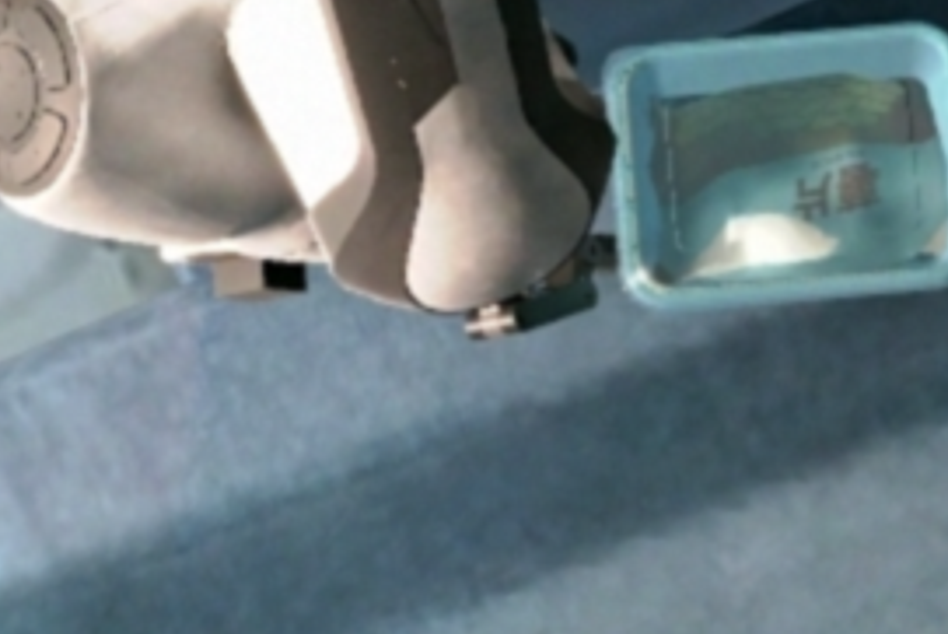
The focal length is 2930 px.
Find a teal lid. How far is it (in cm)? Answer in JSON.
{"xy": [697, 155], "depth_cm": 120.0}
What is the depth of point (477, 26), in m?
0.84
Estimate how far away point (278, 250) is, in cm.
103.9
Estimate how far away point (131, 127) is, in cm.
93.7
